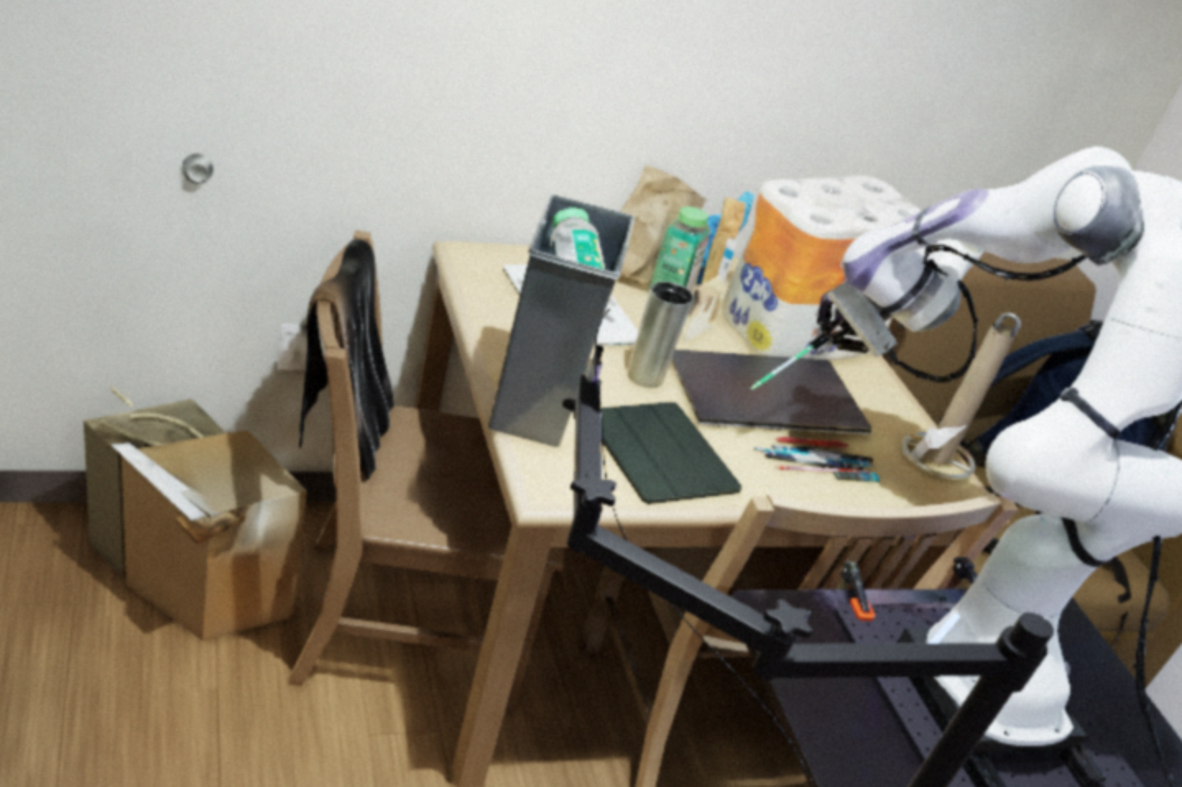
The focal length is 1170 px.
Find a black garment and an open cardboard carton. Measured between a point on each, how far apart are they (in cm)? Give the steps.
Black garment: at (360, 321), depth ~ 223.5 cm
Open cardboard carton: at (234, 551), depth ~ 240.7 cm
Difference in the image plane ~ 53.1 cm
Depth difference = 240.7 - 223.5 = 17.2 cm
Distance = sqrt(difference in the image plane**2 + depth difference**2) = sqrt(53.1**2 + 17.2**2) = 55.8 cm
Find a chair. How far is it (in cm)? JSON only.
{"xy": [401, 510], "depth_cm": 229.2}
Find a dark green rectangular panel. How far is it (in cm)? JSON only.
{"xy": [638, 439], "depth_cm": 205.1}
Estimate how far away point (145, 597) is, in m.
2.605
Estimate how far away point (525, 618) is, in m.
2.048
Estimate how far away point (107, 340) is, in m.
2.554
